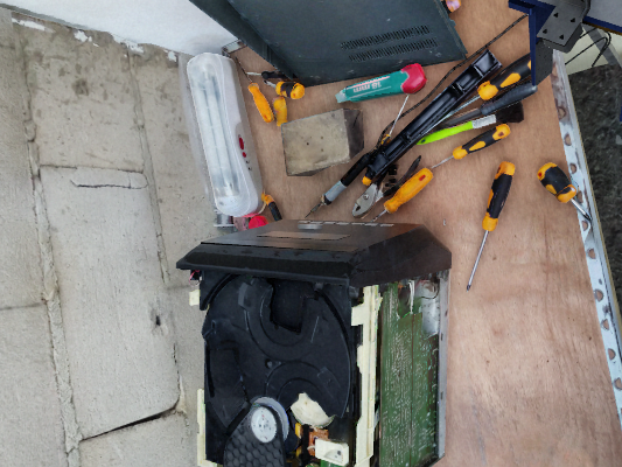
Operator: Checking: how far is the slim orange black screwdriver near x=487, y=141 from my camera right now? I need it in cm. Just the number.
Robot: 89.9
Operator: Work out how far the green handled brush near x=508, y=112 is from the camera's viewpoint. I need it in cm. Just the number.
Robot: 89.4
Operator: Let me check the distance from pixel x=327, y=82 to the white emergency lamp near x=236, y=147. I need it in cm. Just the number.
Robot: 19.7
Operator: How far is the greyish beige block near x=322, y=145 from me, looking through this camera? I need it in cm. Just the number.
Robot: 99.8
